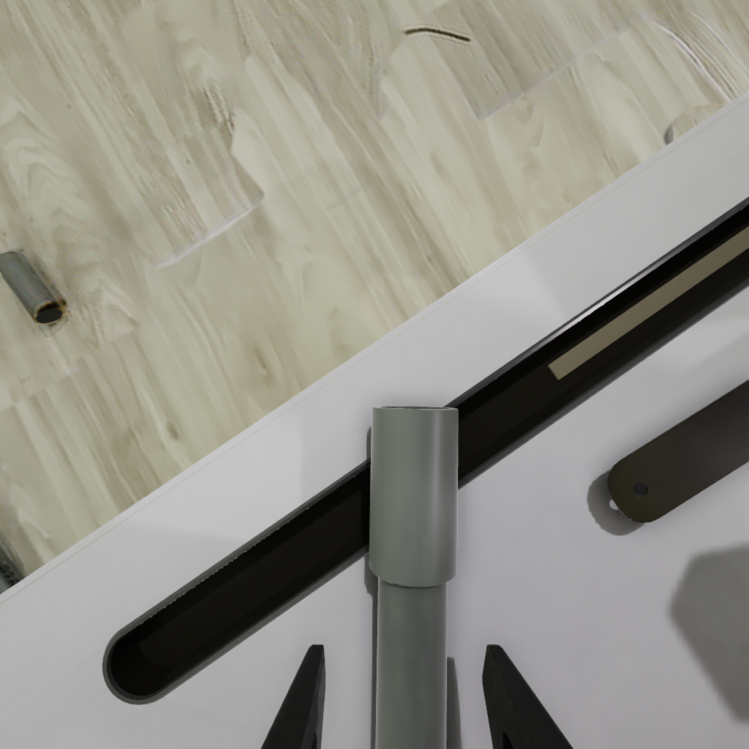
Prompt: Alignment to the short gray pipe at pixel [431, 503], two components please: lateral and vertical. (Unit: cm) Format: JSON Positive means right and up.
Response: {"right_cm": 1, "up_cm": 3}

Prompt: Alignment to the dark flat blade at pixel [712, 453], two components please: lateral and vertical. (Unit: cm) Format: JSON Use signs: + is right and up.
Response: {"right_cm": 10, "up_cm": 4}

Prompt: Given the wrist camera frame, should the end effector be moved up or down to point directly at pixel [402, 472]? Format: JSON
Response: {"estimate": "up"}

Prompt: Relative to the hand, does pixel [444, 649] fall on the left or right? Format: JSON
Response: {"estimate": "right"}

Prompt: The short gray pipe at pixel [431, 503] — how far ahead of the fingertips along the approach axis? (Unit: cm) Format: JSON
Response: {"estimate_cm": 2}

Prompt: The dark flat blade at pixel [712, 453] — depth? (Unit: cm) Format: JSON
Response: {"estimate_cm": 12}

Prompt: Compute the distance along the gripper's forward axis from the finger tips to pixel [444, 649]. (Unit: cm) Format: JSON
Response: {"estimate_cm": 1}

